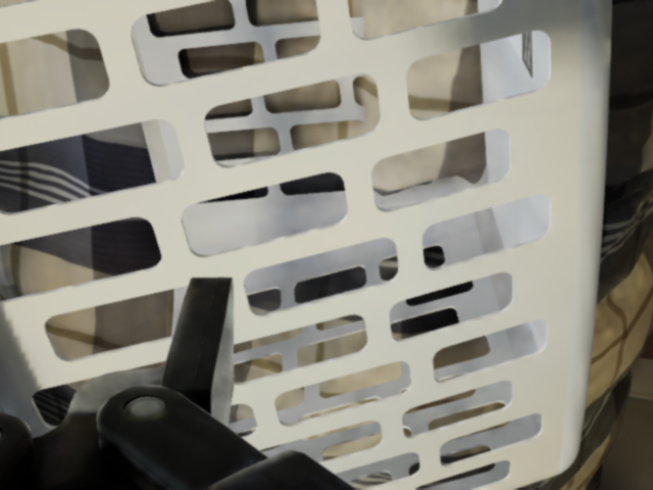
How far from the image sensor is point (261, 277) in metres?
0.715

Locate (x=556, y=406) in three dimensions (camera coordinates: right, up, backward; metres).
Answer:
(0.106, -0.075, -0.431)

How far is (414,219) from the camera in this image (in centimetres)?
33.7

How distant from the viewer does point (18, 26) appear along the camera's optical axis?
10.68 inches

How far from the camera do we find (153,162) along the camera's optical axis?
71.7 cm

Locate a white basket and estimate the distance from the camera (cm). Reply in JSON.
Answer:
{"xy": [553, 127], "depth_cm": 33.0}

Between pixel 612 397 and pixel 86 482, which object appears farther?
pixel 612 397

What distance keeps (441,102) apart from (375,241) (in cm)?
12.1

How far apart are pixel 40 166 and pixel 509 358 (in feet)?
1.491

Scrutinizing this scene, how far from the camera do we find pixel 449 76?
0.626 metres

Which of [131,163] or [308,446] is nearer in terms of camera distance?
[308,446]

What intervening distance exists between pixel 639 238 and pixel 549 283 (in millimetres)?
462

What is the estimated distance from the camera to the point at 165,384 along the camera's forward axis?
0.399ft

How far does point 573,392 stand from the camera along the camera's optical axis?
0.427m

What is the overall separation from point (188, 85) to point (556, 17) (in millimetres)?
123

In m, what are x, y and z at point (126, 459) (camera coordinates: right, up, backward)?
(-0.023, -0.024, -0.105)

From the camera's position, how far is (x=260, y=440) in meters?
0.392

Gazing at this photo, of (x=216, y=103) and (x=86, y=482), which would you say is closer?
(x=86, y=482)
